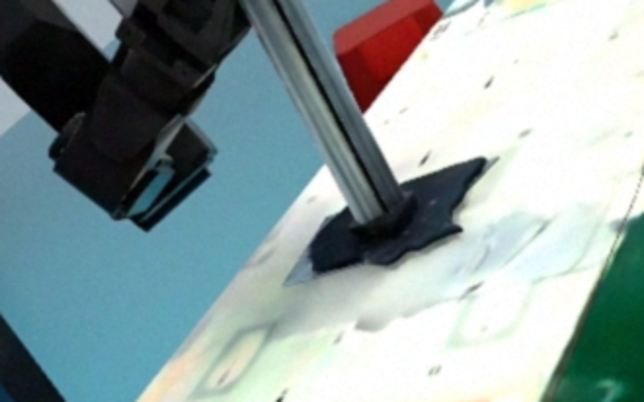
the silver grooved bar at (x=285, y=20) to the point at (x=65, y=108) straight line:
431 mm
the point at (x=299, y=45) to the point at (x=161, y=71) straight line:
101 mm
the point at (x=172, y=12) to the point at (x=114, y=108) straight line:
92 mm
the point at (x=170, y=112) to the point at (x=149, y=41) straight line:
64 mm
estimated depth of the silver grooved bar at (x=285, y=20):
823 mm
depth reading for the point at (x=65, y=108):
1190 mm
